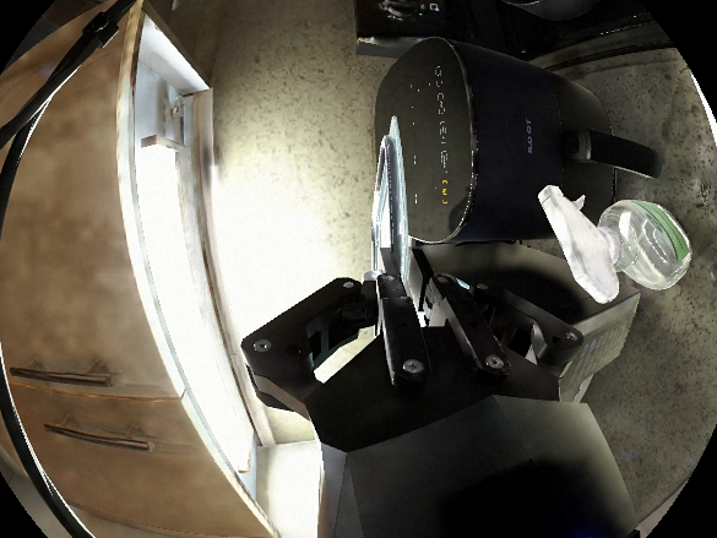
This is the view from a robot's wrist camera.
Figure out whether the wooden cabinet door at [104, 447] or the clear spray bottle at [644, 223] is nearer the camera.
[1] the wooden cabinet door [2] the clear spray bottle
2
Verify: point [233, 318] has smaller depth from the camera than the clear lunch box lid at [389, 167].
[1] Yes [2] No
2
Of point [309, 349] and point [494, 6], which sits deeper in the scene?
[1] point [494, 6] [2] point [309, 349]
1
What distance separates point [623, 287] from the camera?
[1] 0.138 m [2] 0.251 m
2
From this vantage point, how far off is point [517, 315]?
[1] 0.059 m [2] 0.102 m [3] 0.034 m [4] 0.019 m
2
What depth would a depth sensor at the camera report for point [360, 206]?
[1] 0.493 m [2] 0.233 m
1
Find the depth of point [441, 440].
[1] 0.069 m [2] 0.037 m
2
